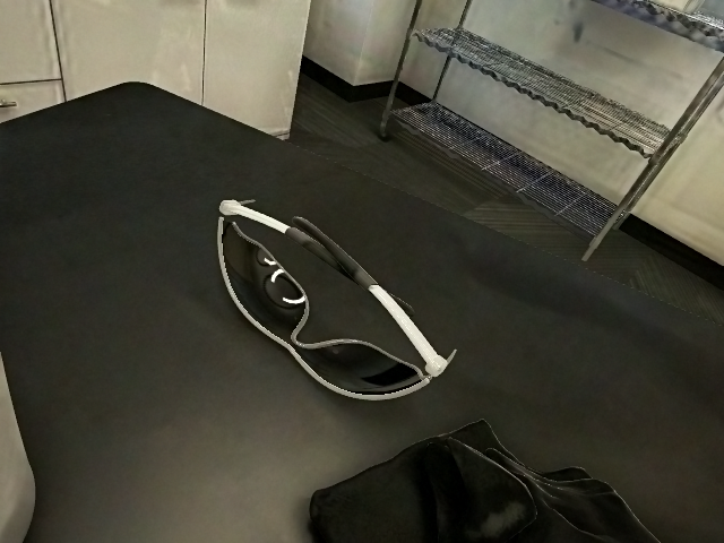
What distance is the spot at pixel <178, 218> from the camera at? No need to be exact.
It's 32 centimetres away.
What's the additional depth of the spot at pixel <54, 6> compared with the spot at pixel <480, 498>? No need to be exact.
The spot at pixel <54, 6> is 108 centimetres farther back.
depth of the glasses at <388, 378>
No need to be exact.
Maybe 25 centimetres.
Order the spot at pixel <34, 130> and the spot at pixel <71, 293> by distance to the camera: which is closest?
The spot at pixel <71, 293> is the nearer one.
How far is the spot at pixel <23, 394> from me, looking through this camera? No need to be exact.
The spot at pixel <23, 394> sits about 21 centimetres away.
the spot at pixel <40, 319> further than 20 centimetres from cam
yes
